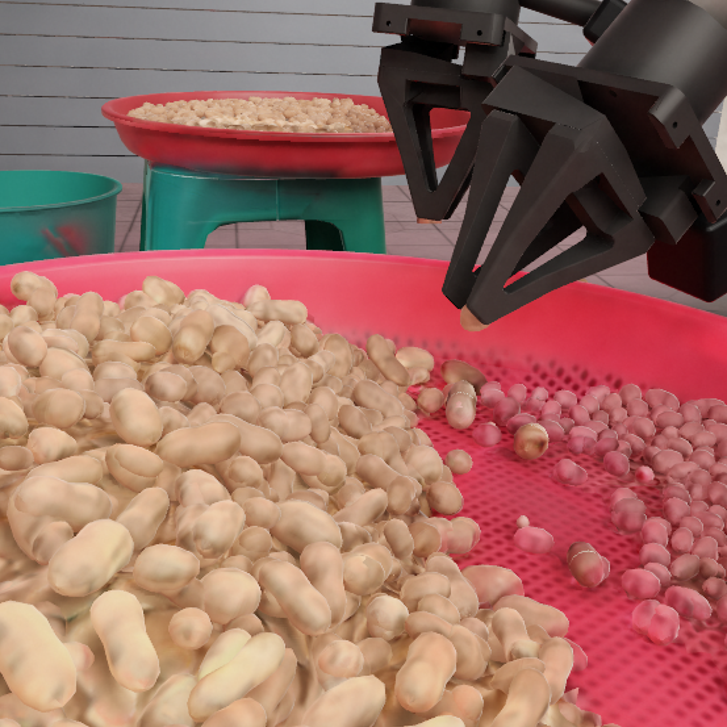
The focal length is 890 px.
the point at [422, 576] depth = 272 mm
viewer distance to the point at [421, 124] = 492 mm
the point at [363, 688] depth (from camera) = 216 mm
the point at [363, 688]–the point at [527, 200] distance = 201 mm
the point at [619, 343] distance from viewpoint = 484 mm
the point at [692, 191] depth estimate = 357 mm
